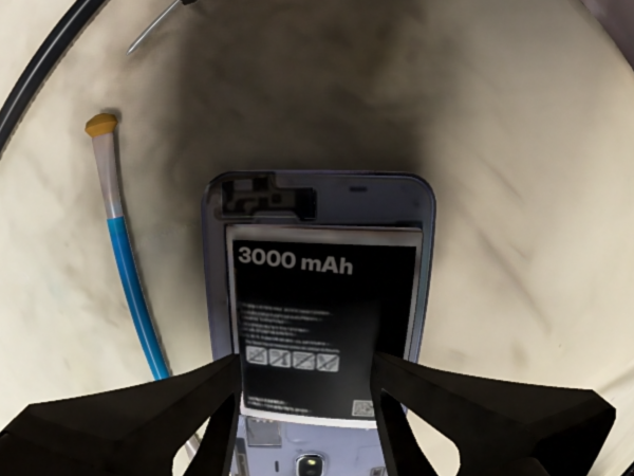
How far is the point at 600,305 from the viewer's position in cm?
13.2

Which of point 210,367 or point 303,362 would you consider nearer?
point 210,367

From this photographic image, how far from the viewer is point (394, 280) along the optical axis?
0.101 metres

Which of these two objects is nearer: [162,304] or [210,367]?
[210,367]

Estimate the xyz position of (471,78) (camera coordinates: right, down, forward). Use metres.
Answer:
(0.060, -0.059, 0.106)

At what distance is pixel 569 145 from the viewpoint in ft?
0.371

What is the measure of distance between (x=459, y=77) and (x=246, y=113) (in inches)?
3.13

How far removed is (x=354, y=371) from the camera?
109 mm

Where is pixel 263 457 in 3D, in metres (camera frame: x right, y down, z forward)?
(-0.022, 0.100, 0.127)

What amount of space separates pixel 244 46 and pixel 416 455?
14.0 cm

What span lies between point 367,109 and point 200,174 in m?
0.062

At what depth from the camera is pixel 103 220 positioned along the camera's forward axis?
0.359 feet

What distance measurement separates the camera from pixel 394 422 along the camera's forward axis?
8.5cm

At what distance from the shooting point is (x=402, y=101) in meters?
0.107

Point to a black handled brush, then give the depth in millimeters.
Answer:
(20, 92), 86 millimeters

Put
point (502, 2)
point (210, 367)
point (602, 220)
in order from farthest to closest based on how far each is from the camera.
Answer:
1. point (602, 220)
2. point (502, 2)
3. point (210, 367)

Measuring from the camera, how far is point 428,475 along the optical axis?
70 millimetres

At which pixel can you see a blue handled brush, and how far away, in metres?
(119, 238), 0.104 metres

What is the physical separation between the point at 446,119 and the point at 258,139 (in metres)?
0.068
